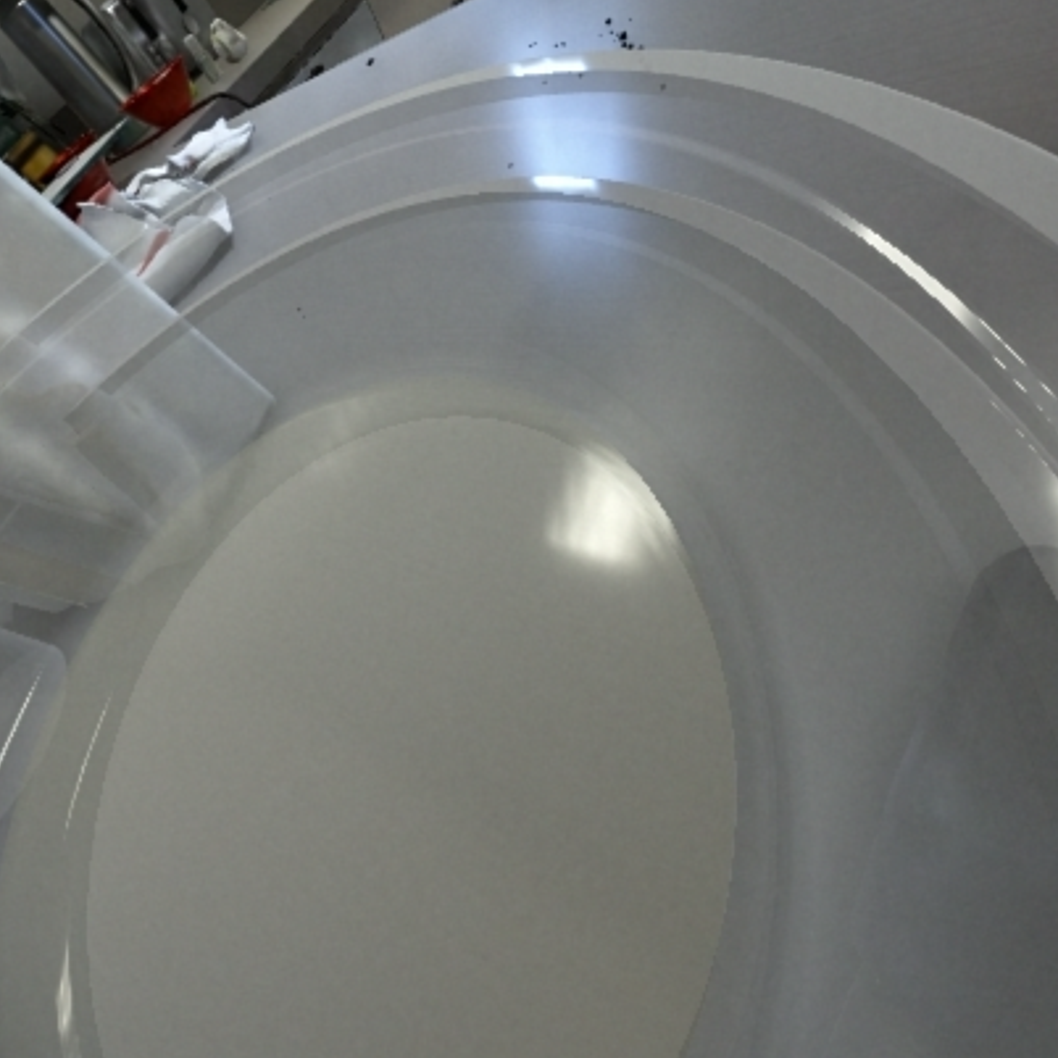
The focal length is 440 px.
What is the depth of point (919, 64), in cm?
15.3
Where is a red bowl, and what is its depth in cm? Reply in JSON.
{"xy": [177, 93], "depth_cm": 85.8}
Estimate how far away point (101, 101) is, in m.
0.961
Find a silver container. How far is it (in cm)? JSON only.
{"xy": [43, 30], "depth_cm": 87.6}
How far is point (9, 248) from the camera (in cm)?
14.0
